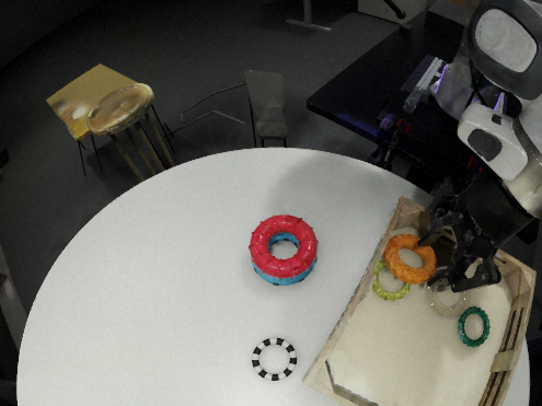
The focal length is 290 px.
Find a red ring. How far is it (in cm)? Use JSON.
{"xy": [258, 252], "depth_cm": 38.2}
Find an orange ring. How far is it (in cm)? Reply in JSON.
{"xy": [393, 250], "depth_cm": 37.6}
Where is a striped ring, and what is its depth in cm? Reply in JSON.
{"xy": [280, 340], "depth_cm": 35.9}
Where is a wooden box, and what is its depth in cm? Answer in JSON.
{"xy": [376, 367], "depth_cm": 32.5}
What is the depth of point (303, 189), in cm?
49.1
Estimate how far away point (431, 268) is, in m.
0.35
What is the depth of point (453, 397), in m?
0.28
